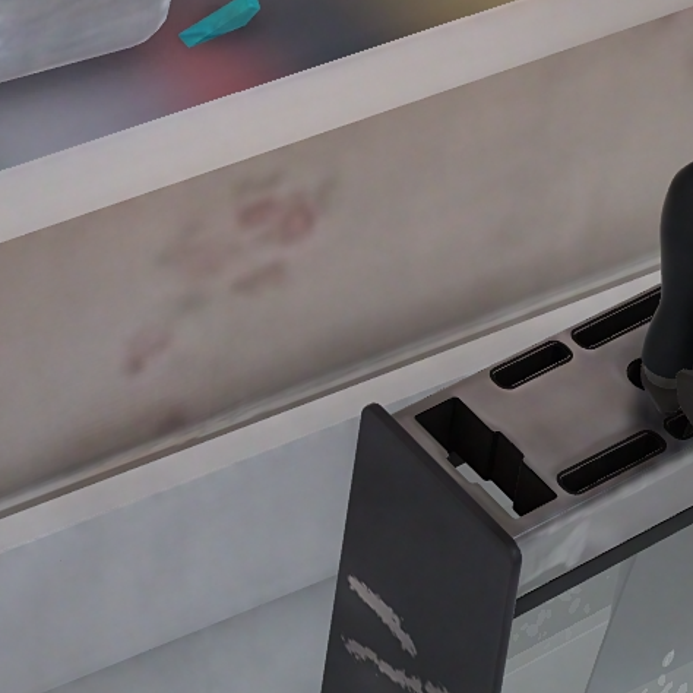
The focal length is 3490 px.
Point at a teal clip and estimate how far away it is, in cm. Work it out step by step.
Location: (237, 12)
Edge pixels: (186, 45), (257, 1)
Apparent size = sqrt((257 - 186)**2 + (45 - 1)**2) = 84 px
True size ~ 2.3 cm
Depth = focal length * true size / apparent size = 3490 * 2.3 / 84 = 95.6 cm
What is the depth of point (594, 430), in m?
1.256
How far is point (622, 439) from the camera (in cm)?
125.4
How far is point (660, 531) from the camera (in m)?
1.277
